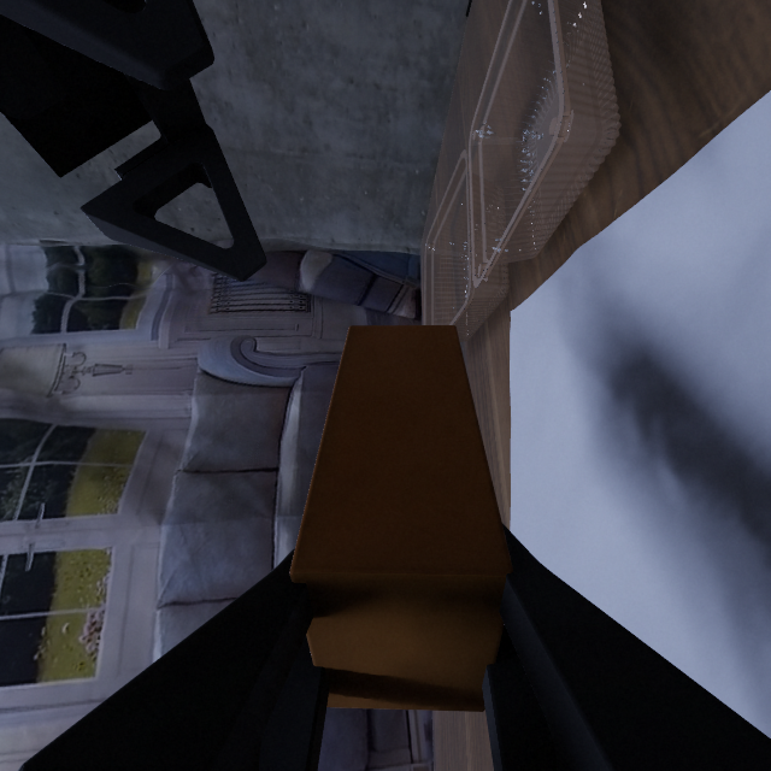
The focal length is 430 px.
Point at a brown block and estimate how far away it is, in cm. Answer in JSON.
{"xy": [427, 575], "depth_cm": 7.2}
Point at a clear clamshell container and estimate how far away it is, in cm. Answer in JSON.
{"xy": [524, 112], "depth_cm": 31.0}
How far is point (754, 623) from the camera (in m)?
0.122
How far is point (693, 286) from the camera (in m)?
0.153
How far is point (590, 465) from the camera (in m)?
0.211
